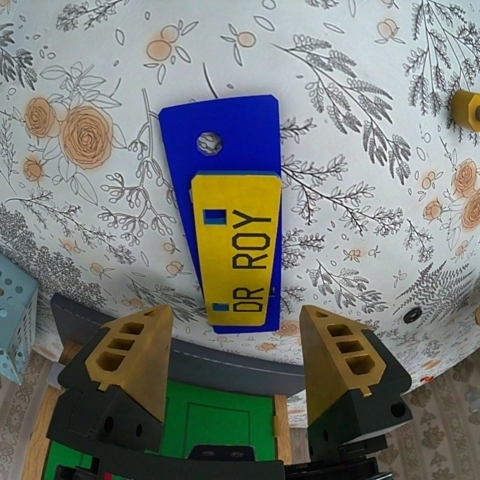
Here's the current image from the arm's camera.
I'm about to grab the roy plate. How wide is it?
The true width of the roy plate is 45 millimeters.

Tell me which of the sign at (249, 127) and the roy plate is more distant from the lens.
Comparing how far the sign at (249, 127) and the roy plate are from the camera, the farther is the roy plate.

